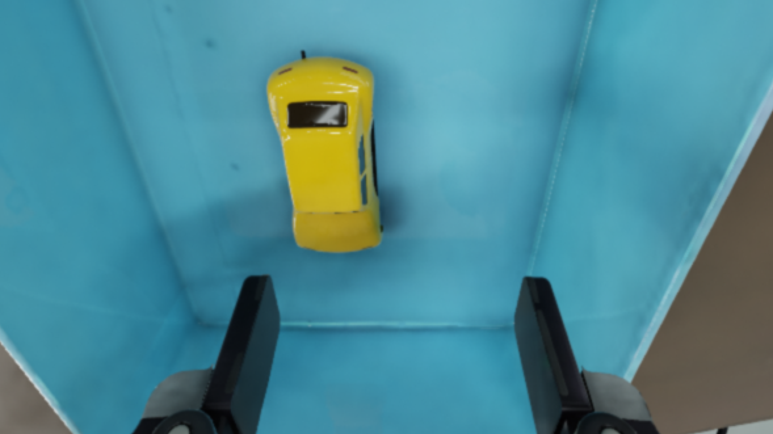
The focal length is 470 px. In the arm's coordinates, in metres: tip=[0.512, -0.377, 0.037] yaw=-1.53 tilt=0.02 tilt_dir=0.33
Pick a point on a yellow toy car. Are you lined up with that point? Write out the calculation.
Yellow toy car: at (320, 139)
Where the gripper would land: (398, 111)
Offset right in the picture ≈ -0.033 m
Offset up in the picture ≈ 0.003 m
Picture right, in the arm's axes = (cos(yaw), sin(yaw)) = (cos(-1.53), sin(-1.53)) = (0.041, -0.999)
Picture up, in the arm's axes = (-sin(yaw), cos(yaw)) = (0.999, 0.041)
Move = offset right × picture right + offset up × picture up = -0.033 × (0.041, -0.999) + 0.003 × (0.999, 0.041) = (0.002, 0.033) m
Goal = tip + move = (0.512, -0.377) + (0.002, 0.033) = (0.514, -0.344) m
Length of the move = √(0.002² + 0.033²) = 0.033 m
Lined up (within 0.02 m)? 0.033 ≥ 0.02, so no
